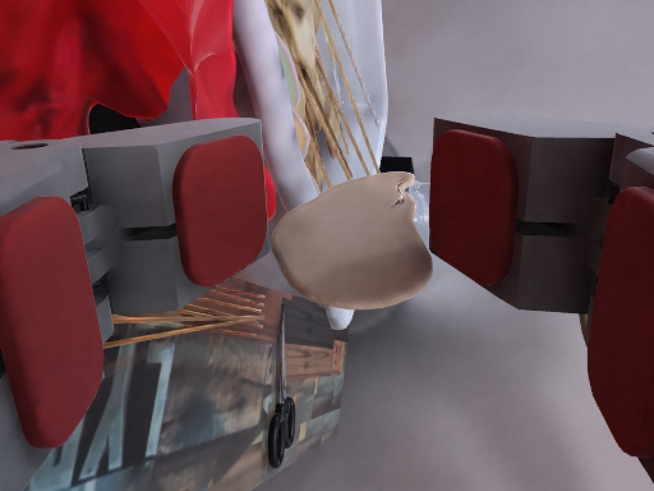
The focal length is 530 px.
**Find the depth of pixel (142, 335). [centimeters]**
The camera is 29.3 centimeters from pixel (142, 335).

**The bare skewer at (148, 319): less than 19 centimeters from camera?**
Nope.

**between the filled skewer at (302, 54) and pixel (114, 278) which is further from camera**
It would be the filled skewer at (302, 54).

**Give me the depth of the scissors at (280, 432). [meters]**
It's roughly 0.533 meters from the lens.

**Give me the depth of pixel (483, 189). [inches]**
Roughly 4.2 inches.

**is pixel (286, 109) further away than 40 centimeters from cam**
Nope.

